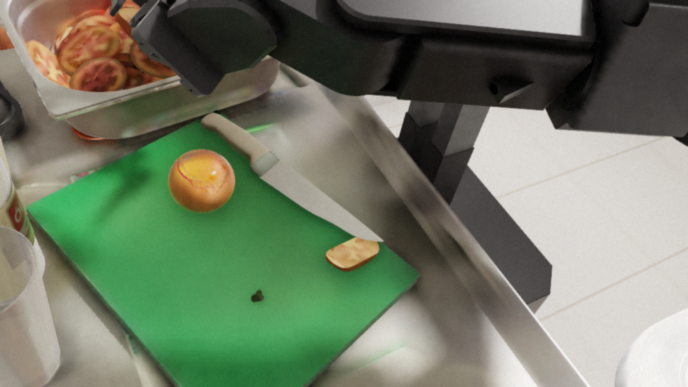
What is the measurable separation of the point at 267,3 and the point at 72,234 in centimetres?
37.2

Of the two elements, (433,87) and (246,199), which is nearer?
(433,87)

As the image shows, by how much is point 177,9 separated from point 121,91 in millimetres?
285

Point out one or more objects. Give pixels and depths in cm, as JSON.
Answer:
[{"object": "tomato slice", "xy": [358, 252], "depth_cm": 59.6}, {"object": "kitchen knife", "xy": [288, 186], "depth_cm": 64.7}]

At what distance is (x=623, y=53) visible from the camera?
0.322 metres

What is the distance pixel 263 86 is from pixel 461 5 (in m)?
0.464

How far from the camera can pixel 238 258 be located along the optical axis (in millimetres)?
589

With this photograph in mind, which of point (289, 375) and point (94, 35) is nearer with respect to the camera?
point (289, 375)

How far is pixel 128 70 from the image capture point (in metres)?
0.714

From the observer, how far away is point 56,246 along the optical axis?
0.580 meters

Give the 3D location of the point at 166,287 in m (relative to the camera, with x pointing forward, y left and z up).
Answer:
(0.557, 0.169, -0.089)

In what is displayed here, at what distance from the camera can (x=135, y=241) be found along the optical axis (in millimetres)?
585

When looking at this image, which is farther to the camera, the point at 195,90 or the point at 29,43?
the point at 29,43

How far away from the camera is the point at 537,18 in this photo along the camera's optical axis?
0.323 m

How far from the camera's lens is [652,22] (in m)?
0.309

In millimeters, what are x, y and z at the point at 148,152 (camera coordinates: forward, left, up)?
(666, 222, 47)

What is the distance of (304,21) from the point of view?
32.2 centimetres

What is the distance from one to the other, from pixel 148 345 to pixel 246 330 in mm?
86
